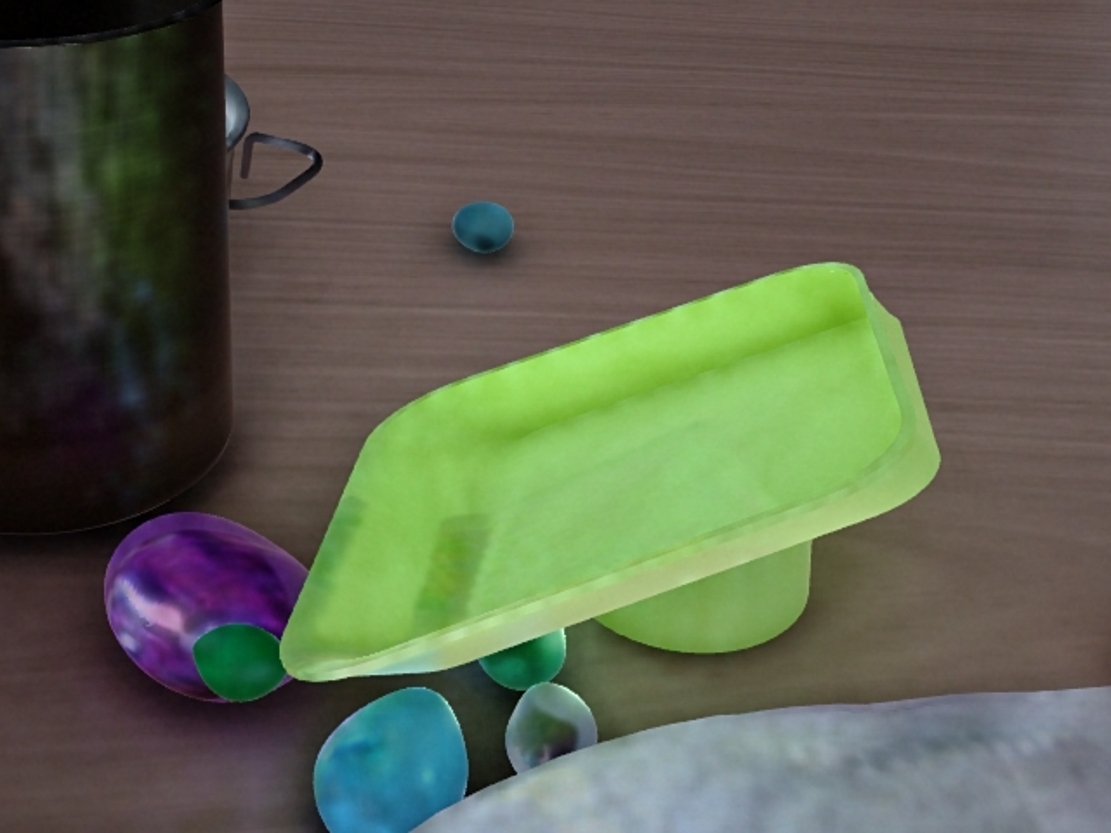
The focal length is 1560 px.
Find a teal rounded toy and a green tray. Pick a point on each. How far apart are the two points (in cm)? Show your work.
Teal rounded toy: at (407, 750), depth ≈ 22.5 cm
Green tray: at (667, 486), depth ≈ 26.4 cm
Gap across the image ≈ 5.3 cm
Depth gap = 26.4 − 22.5 = 3.9 cm
Total distance = √(gap across the image² + depth gap²) = √(5.3² + 3.9²) = 6.6 cm
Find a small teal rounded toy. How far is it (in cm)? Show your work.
Location: (481, 228)
Edges: (453, 227), (513, 227)
Size in pixels = 513 − 453 = 60 px
Actual size ≈ 1.5 cm
Depth = focal length × actual size / size in pixels = 1560 × 1.5 / 60 = 39.0 cm
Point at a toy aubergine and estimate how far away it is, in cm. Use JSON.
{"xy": [195, 571], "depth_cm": 23.7}
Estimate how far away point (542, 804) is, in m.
0.22
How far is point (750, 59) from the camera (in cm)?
52.4
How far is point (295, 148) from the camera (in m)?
0.35
